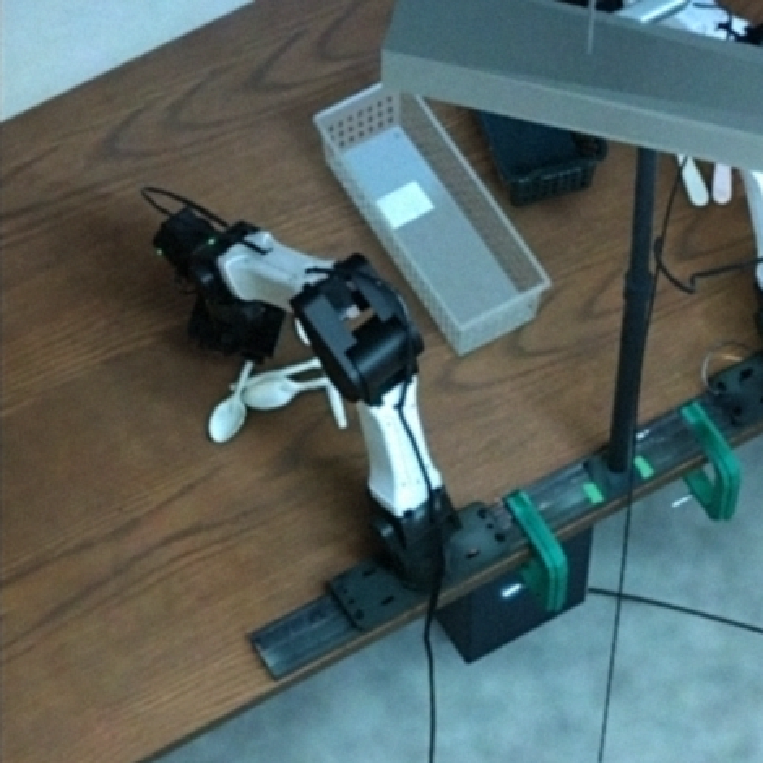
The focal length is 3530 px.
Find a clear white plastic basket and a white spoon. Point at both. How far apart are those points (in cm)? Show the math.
Clear white plastic basket: at (383, 171), depth ≈ 419.6 cm
White spoon: at (281, 393), depth ≈ 404.5 cm
Gap in the image plane ≈ 29.2 cm
Depth gap = 419.6 − 404.5 = 15.1 cm
Total distance = √(gap in the image plane² + depth gap²) = √(29.2² + 15.1²) = 32.9 cm
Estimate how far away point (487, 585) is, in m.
4.527
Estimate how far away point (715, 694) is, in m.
4.720
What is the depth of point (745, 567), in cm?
480.6
